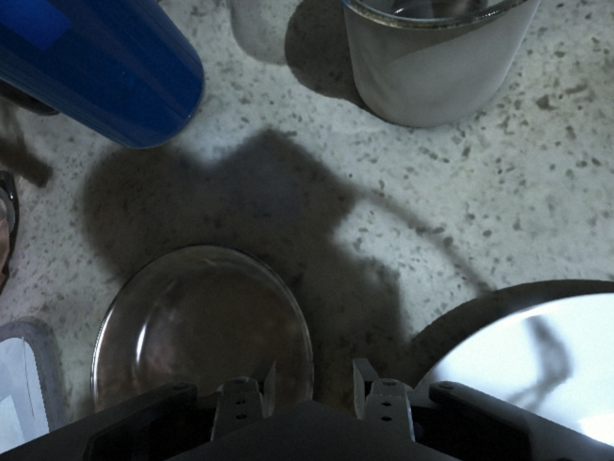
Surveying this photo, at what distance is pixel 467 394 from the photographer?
94 mm

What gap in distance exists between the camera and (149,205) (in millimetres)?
229

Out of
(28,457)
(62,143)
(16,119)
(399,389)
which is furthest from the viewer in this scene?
(16,119)

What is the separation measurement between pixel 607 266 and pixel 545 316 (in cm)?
4.9

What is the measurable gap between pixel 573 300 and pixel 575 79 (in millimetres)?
125

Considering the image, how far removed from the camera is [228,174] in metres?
0.216

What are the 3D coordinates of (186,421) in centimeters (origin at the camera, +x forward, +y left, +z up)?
(9.8, 3.8, -6.0)

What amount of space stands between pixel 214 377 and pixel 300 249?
0.304ft

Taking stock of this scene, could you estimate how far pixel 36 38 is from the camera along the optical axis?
0.142m

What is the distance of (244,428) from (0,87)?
328 mm

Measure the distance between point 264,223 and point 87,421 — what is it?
13.5cm

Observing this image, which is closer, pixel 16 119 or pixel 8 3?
pixel 8 3

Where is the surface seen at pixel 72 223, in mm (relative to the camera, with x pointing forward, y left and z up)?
(246, 181, 5)

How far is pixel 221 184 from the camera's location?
0.708ft

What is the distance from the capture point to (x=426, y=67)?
13.7cm

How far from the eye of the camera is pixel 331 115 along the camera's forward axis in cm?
20.4

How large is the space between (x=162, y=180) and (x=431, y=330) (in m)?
0.207

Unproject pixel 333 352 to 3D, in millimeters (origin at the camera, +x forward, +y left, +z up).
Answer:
(172, -15, -69)

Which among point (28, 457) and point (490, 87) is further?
point (490, 87)

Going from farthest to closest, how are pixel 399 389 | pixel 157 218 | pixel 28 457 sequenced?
pixel 157 218 → pixel 399 389 → pixel 28 457

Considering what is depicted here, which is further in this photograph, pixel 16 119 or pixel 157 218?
pixel 16 119

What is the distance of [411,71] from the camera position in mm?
141

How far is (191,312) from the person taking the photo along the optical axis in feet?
0.658
